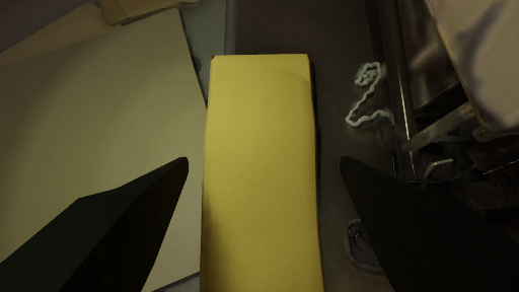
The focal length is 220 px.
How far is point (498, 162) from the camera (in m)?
0.061
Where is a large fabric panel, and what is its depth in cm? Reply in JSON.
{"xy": [87, 16], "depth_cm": 22.4}
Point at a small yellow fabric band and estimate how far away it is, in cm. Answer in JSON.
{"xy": [275, 151], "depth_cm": 8.3}
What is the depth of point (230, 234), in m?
0.081
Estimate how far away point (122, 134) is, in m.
0.186
